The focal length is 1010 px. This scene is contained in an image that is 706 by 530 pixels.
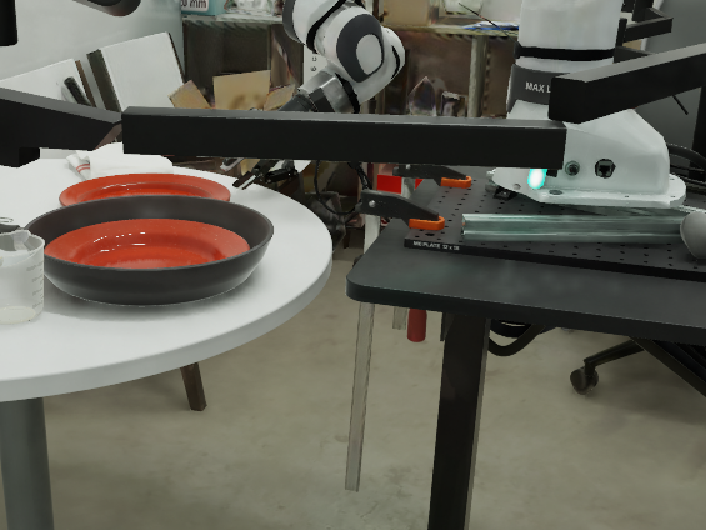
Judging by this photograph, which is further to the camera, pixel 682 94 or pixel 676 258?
pixel 682 94

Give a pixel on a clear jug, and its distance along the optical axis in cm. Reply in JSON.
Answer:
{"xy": [18, 276], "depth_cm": 108.8}

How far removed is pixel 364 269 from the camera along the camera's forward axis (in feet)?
3.595

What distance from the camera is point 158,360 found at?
1.064m

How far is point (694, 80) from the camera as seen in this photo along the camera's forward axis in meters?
0.706

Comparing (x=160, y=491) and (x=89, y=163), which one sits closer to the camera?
(x=89, y=163)

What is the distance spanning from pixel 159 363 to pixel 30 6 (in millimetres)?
1807

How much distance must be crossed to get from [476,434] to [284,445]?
100.6cm

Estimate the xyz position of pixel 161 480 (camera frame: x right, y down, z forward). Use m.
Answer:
(-0.413, 0.466, 2.169)

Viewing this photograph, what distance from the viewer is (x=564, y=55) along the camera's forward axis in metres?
1.137

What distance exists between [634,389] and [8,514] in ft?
5.591

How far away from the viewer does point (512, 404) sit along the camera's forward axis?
2.563m

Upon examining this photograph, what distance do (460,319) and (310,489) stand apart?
3.209 ft

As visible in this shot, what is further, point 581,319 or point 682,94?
point 682,94

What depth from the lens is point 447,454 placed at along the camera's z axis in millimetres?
1368

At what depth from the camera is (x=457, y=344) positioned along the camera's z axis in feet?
4.309

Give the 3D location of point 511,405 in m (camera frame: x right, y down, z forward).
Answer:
(0.399, 0.354, 2.557)

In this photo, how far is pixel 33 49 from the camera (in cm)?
261.2
